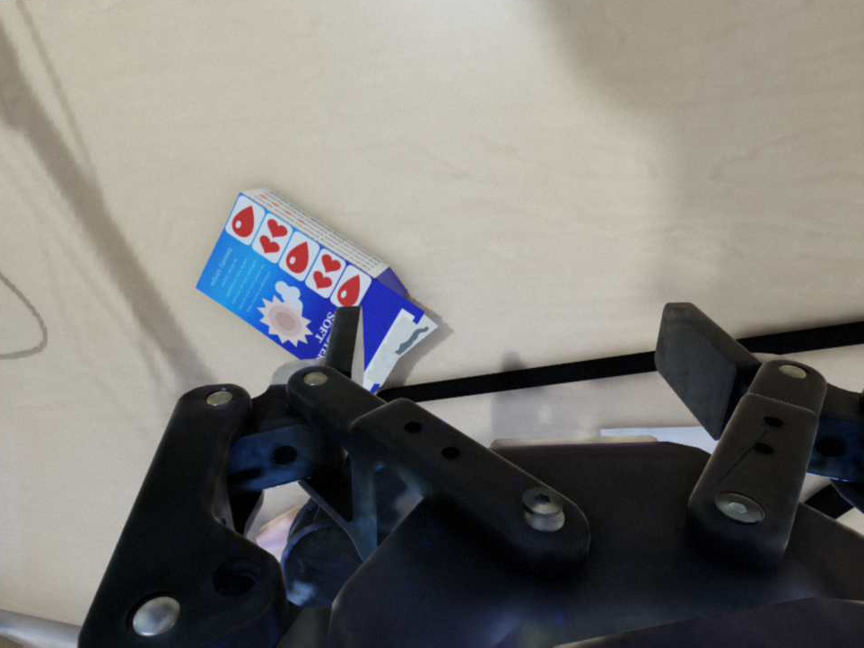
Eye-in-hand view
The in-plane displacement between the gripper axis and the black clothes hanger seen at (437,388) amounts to 0.3 inches to the left and 4.9 inches down.
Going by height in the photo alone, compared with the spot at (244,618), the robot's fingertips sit higher.
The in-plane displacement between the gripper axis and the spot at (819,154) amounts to 7.2 inches to the right and 1.1 inches up.
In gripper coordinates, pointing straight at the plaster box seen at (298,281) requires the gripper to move down.
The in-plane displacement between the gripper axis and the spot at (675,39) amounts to 4.3 inches to the right and 3.2 inches up.
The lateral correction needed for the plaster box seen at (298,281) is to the left.
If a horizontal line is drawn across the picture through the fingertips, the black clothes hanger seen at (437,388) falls below it.
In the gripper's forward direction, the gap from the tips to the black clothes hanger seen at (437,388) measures 6.1 inches.
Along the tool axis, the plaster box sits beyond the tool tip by 6.3 inches.
